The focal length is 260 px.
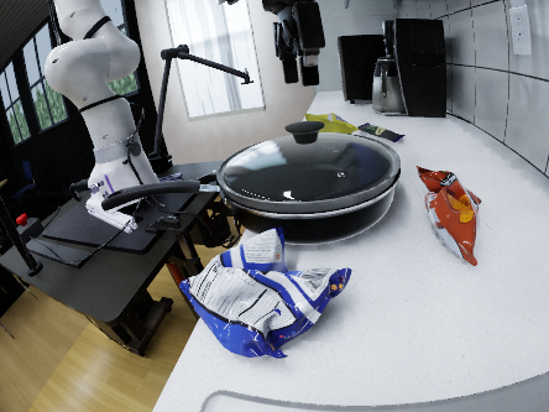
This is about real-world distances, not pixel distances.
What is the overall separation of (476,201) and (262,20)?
196.7 cm

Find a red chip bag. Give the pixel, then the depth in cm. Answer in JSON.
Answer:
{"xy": [453, 227], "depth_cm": 25.2}

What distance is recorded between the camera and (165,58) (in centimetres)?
69.6

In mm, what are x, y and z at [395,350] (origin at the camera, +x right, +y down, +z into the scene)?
(103, 124, 185)

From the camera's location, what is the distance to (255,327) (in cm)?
19.3

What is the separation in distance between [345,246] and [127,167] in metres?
0.473

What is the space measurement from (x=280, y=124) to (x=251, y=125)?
24.5 cm

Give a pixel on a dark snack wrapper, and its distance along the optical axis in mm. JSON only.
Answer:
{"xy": [378, 131], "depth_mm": 658}

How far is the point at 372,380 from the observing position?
16.7 cm

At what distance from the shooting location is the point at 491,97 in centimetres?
54.2

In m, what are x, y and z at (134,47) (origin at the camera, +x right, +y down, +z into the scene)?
(-0.328, -0.368, 0.473)

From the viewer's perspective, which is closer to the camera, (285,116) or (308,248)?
(308,248)

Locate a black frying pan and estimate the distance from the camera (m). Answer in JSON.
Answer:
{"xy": [256, 222], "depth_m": 0.321}

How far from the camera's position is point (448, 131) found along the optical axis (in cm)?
65.1

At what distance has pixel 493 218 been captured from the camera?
0.972 feet

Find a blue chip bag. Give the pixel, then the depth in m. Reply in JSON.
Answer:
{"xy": [226, 298], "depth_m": 0.216}

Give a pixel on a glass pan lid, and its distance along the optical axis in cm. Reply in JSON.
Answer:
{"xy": [359, 176], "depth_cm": 29.4}

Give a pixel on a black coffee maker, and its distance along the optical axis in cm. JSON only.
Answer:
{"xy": [418, 36], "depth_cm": 65.9}

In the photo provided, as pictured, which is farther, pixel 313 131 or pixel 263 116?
pixel 263 116

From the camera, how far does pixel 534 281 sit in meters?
0.187

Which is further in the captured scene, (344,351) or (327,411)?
(344,351)

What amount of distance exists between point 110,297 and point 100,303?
0.067 ft

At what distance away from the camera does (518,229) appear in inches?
10.31
